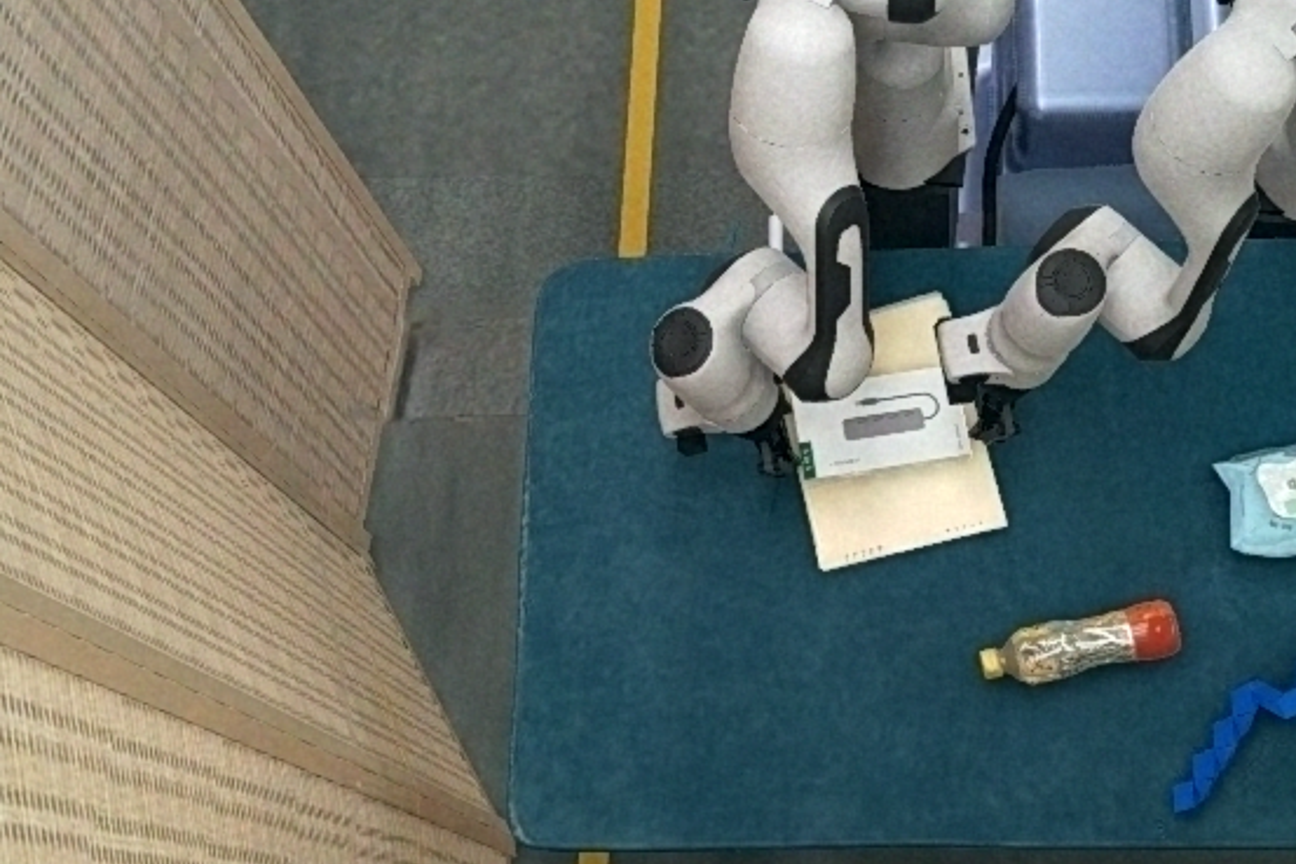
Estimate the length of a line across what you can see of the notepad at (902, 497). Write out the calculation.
True size ≈ 21.4 cm
Endpoints: (809, 519), (993, 477)
Size in the image = √((993 - 809)² + (519 - 477)²) = 189 px
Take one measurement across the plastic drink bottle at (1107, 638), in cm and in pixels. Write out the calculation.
True size ≈ 19.0 cm
Endpoints: (1000, 662), (1175, 624)
Size in the image = √((1175 - 1000)² + (662 - 624)²) = 179 px
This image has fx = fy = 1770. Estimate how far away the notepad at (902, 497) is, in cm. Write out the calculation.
Distance = focal length × true size / size in the image = 1770 × 21.4 / 189 = 200.4 cm
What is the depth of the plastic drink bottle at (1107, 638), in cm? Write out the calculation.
Distance = focal length × true size / size in the image = 1770 × 19.0 / 179 = 187.9 cm
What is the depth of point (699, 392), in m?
1.741
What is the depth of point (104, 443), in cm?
168.3
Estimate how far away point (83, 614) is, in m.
1.344
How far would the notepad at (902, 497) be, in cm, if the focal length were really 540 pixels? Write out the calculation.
Distance = focal length × true size / size in the image = 540 × 21.4 / 189 = 61.1 cm
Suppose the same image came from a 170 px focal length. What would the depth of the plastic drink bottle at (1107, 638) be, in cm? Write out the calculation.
Distance = focal length × true size / size in the image = 170 × 19.0 / 179 = 18.0 cm
